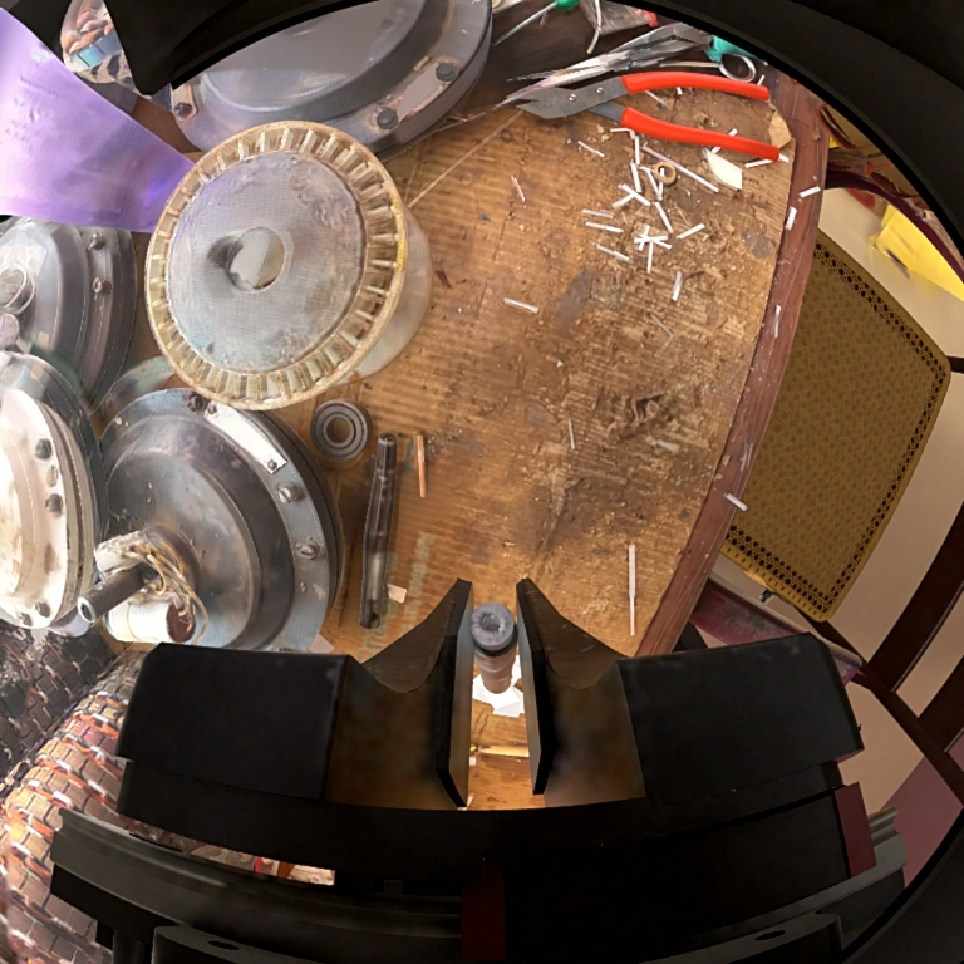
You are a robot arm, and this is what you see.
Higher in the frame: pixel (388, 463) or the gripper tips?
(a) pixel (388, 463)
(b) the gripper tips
(a) pixel (388, 463)
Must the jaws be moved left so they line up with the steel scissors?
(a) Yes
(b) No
(b) No
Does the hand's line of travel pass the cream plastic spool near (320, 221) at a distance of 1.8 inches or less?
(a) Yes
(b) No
(b) No
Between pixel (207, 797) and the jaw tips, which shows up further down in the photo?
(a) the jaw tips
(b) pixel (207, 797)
(b) pixel (207, 797)
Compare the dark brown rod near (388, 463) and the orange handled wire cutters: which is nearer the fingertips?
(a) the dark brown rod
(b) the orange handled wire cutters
(a) the dark brown rod
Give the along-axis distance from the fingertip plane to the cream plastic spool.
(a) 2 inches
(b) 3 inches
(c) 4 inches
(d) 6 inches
(c) 4 inches
